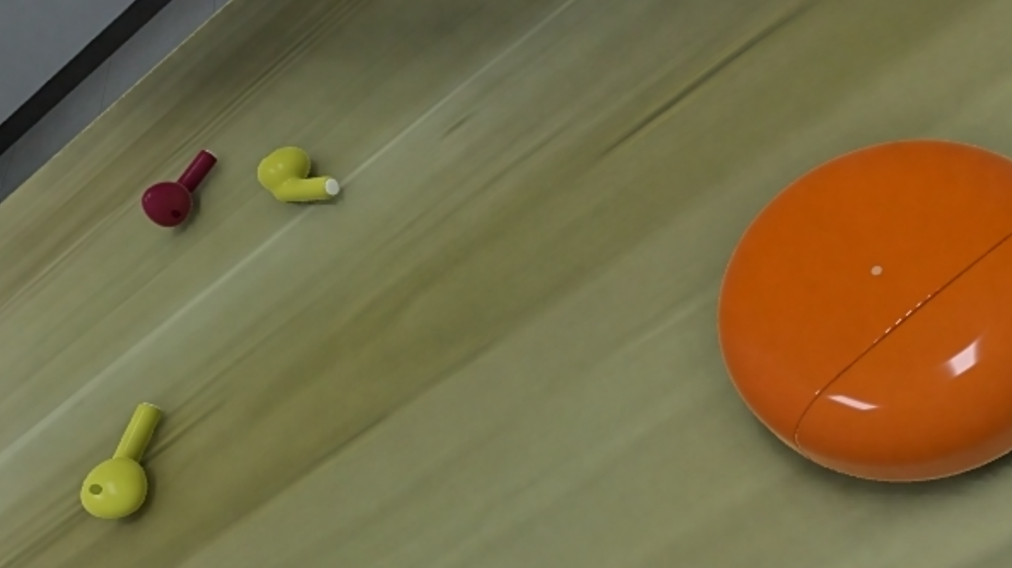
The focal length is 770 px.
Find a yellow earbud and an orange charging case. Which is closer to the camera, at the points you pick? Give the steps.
Yellow earbud: at (294, 169), depth ≈ 23.2 cm
Orange charging case: at (835, 350), depth ≈ 9.9 cm
Compare the depths: 9.9 < 23.2
Answer: orange charging case
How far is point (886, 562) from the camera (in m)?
0.107
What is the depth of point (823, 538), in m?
0.113
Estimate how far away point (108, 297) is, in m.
0.277
